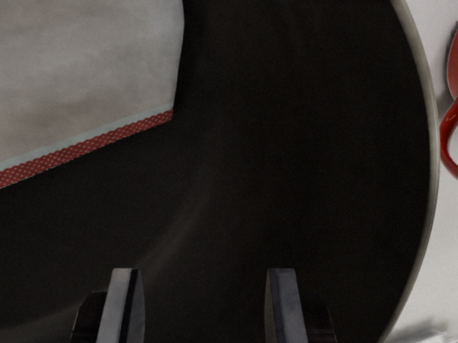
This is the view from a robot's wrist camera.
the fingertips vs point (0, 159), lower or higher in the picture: Lower
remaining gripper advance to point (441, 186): 15.5cm
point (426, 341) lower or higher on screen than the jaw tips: Lower
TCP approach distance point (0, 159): 5.1cm
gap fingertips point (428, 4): 17.3cm
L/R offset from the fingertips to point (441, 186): Right by 13.7cm
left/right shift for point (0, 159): Left by 6.9cm
